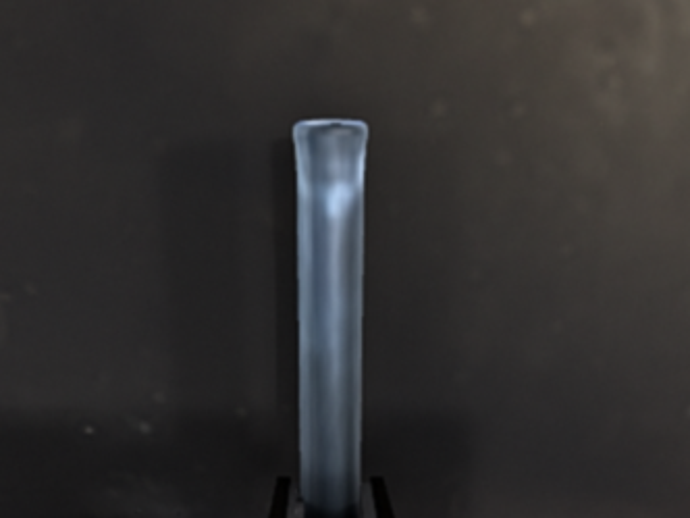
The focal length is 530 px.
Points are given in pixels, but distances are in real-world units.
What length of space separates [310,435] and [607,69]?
124 mm

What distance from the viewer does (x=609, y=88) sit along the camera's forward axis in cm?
14.7

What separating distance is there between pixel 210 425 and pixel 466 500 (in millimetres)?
85

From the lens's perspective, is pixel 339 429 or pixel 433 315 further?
pixel 433 315

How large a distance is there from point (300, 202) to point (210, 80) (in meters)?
0.053

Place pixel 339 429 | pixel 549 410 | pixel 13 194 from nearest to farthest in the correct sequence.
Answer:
pixel 339 429 < pixel 13 194 < pixel 549 410

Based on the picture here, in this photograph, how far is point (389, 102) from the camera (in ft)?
0.475

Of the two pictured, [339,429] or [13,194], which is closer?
[339,429]

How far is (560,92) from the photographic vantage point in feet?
0.480

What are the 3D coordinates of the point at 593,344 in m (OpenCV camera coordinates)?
(0.074, 0.025, 0.162)

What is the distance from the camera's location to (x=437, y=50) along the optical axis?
0.468 ft

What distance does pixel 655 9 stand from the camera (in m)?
0.143

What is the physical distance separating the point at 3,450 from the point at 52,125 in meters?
0.103

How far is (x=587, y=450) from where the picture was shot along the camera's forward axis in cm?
16.9

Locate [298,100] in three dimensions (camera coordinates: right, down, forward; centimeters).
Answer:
(-1.3, -4.4, 14.4)

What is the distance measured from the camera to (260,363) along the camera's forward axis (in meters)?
0.159

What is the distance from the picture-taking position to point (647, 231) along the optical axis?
6.12 inches
